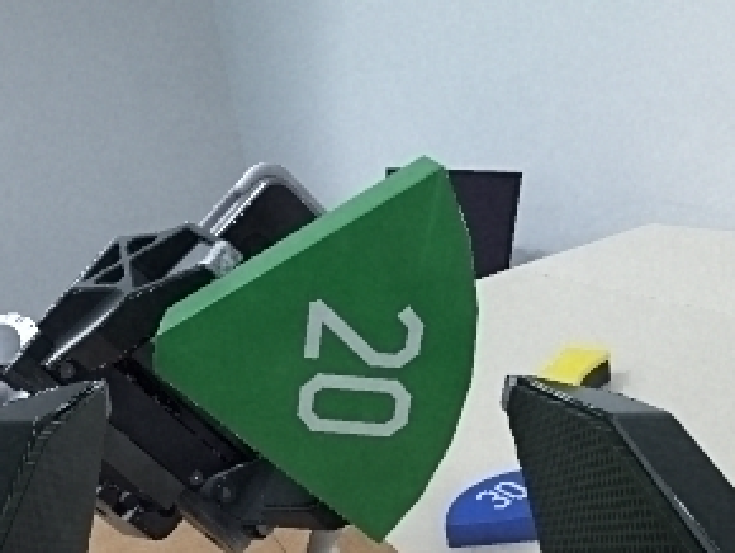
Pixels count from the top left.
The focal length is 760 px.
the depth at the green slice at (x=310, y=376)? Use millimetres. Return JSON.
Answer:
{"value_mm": 114}
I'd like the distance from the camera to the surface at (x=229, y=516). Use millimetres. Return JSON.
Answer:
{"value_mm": 186}
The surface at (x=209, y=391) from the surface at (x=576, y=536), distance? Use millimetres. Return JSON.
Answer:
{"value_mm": 55}
